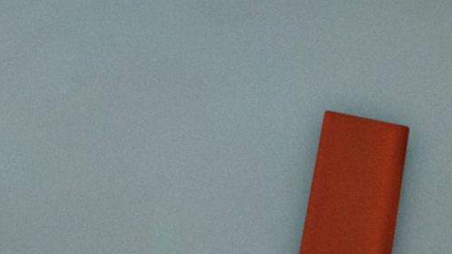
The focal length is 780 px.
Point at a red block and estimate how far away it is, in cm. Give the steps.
Location: (350, 189)
Opposite edges: (308, 202), (396, 218)
Span in pixels = √((396 - 308)² + (218 - 202)²) = 89 px
Actual span ≈ 2.8 cm
Distance = focal length · actual span / span in pixels = 780 · 2.8 / 89 = 24.5 cm
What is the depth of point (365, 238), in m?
0.246
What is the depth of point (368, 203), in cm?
24.9
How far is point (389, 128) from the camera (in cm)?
25.6
